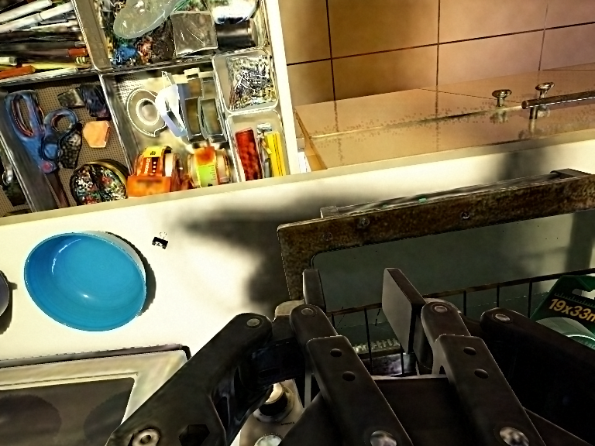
the black spool at (228, 40) vs the blue bowl at (95, 263) nearer camera: blue bowl
viewer distance to point (481, 180) (centimetres): 39
point (297, 328) camera range (centimetres): 11
point (112, 205) distance from lens (centimetres): 39
depth to point (123, 433) (centimetres): 7
